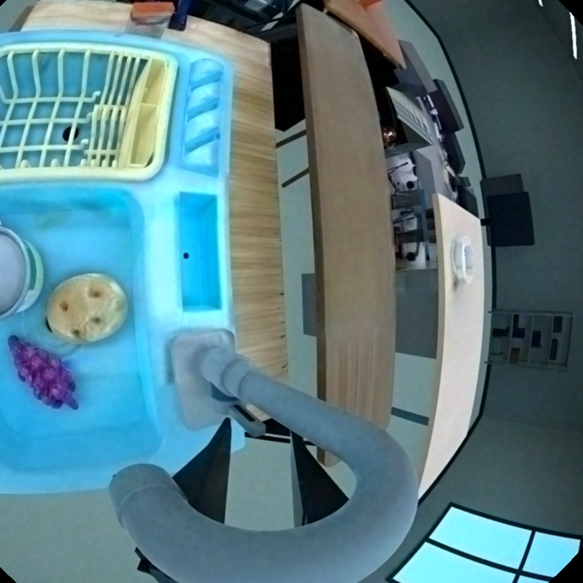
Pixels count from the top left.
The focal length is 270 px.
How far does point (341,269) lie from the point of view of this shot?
278 millimetres
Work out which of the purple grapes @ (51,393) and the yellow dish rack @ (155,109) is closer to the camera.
The purple grapes
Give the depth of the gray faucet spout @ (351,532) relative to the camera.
40 millimetres
